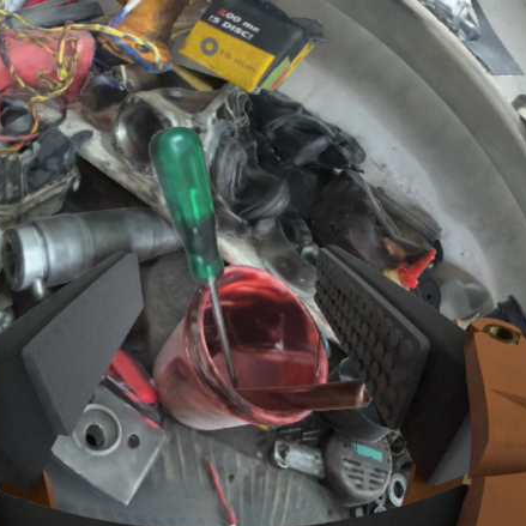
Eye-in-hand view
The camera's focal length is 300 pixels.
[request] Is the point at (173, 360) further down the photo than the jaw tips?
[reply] Yes
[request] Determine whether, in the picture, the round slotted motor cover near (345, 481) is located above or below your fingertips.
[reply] Below
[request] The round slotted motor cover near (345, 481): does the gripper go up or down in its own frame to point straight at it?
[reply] Down
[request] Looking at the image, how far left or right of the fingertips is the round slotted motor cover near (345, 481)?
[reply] Right 0.111 metres
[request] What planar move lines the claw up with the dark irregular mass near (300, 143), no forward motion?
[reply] Right 0.078 metres, up 0.074 metres
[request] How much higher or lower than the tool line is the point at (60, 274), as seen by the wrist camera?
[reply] Down 0.029 metres
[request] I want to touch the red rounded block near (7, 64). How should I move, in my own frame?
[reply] Left 0.221 metres, up 0.176 metres, forward 0.149 metres
